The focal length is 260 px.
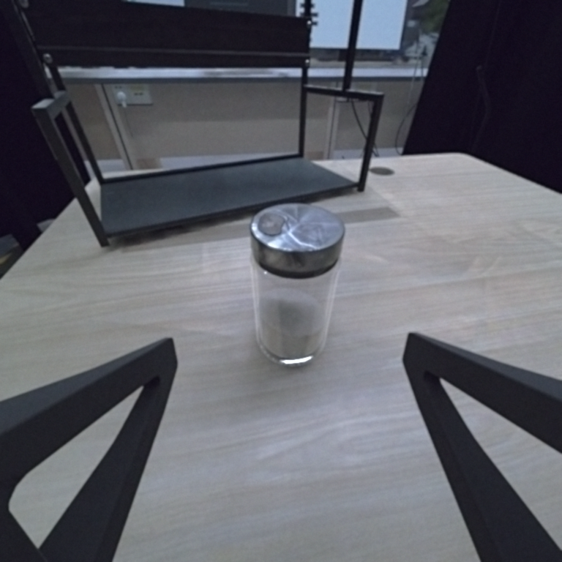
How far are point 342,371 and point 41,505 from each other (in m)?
0.191

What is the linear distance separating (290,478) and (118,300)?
0.214 m

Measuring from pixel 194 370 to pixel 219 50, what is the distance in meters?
0.474

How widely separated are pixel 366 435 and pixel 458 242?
0.282 m

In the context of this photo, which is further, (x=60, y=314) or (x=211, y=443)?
(x=60, y=314)

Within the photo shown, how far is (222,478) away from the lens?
14.9cm

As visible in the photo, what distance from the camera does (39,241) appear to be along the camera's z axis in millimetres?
329

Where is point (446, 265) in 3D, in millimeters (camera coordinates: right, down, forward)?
(187, -17, 298)

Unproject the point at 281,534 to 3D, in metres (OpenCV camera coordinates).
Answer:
(0.000, 0.127, 0.132)

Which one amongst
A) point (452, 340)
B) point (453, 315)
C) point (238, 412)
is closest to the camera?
point (238, 412)

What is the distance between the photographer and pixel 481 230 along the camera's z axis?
35.7 centimetres

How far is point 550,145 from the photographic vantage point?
3.398ft

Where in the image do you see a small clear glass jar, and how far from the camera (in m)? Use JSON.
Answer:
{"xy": [301, 322], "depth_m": 0.167}

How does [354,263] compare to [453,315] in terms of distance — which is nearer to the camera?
[453,315]

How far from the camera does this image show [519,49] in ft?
3.767

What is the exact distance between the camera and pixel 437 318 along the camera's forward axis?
0.786ft

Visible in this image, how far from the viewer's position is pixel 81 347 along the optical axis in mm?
213

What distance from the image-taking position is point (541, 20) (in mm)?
1059
